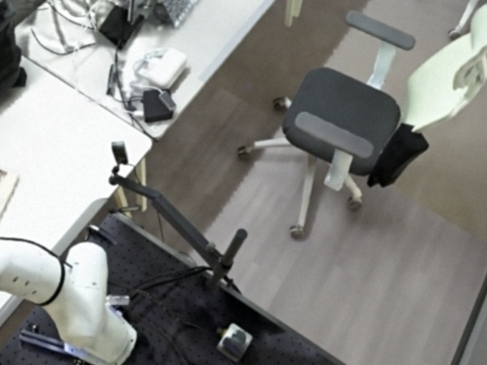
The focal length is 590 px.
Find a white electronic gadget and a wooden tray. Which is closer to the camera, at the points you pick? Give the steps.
White electronic gadget: at (172, 65), depth ≈ 228.3 cm
Wooden tray: at (4, 182), depth ≈ 201.7 cm
Comparison: 201.7 < 228.3
Closer: wooden tray
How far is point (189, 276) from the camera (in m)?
1.87
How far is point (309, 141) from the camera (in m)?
2.60
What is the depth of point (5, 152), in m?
2.11
